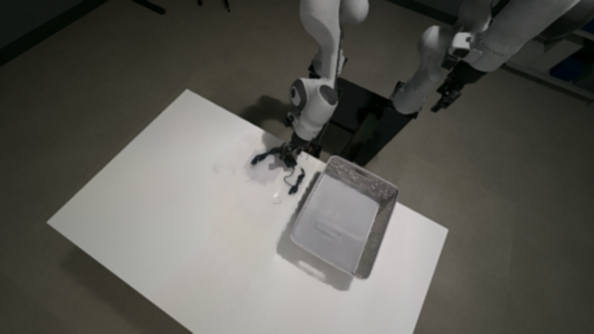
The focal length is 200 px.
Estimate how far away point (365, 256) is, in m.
0.710
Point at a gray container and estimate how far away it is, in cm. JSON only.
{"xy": [344, 215], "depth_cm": 80.0}
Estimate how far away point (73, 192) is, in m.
1.506
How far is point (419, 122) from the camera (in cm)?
193.6
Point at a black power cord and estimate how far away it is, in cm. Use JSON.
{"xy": [292, 164], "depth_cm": 83.0}
